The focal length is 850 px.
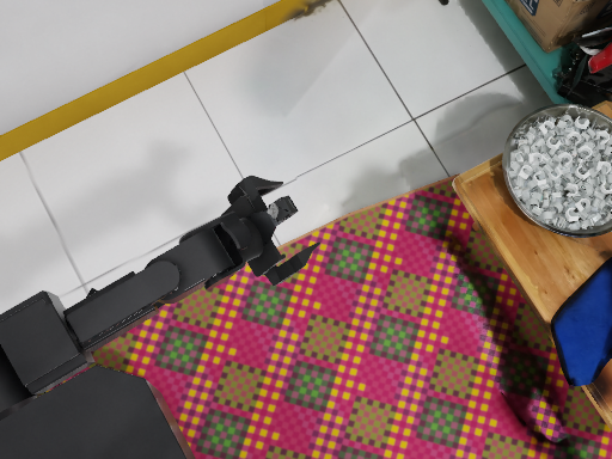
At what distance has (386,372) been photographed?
1.72m

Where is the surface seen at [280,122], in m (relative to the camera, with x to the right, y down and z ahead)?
(-0.057, -0.237, 1.883)

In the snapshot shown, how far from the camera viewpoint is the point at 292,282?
1.77 m

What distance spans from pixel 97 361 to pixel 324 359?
456 mm

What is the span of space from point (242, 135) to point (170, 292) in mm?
859

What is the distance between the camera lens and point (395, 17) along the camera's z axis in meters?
1.97

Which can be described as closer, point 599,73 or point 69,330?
point 69,330

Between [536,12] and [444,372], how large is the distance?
0.74 metres

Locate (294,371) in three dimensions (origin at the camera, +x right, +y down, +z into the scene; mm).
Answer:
(-23, 285, 1713)

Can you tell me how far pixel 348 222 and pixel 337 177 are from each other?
10.7 cm

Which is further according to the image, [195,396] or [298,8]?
[298,8]

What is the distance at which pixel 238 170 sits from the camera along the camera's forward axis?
1.85 meters

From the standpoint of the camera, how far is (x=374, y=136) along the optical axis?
187.8 centimetres

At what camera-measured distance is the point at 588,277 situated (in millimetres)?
1466

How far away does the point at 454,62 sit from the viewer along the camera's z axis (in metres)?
1.94

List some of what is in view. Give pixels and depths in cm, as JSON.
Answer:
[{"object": "bowl", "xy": [551, 110], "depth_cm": 151.2}]

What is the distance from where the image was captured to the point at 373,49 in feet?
6.38

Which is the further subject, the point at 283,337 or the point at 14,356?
the point at 283,337
